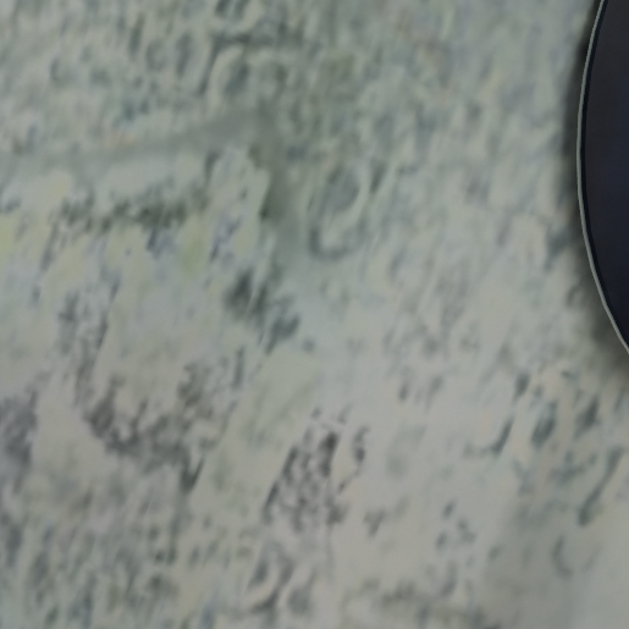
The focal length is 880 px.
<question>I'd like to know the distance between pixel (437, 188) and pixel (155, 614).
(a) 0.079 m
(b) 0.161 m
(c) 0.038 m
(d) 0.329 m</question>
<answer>a</answer>
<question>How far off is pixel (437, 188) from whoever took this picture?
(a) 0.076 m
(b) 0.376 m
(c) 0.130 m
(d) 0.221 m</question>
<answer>c</answer>
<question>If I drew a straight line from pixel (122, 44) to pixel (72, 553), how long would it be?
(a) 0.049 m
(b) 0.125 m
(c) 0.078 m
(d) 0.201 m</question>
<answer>c</answer>
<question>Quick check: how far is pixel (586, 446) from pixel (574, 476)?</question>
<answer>0.005 m.</answer>
